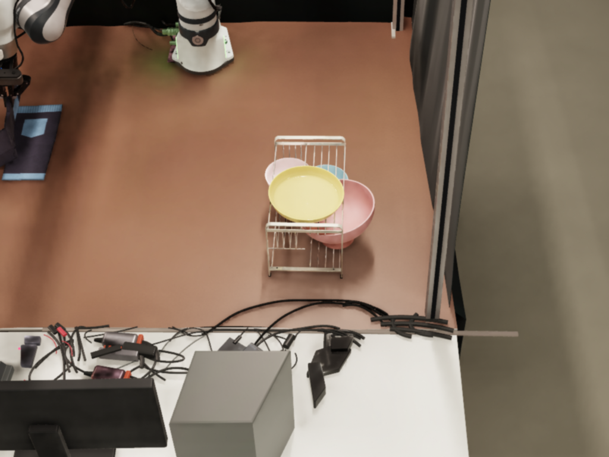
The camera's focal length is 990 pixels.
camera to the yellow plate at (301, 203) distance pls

Roughly 7.9 feet

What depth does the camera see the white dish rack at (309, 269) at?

Roughly 8.0 feet

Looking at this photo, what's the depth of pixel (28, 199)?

Roughly 8.7 feet

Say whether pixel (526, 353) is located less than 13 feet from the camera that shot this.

Yes

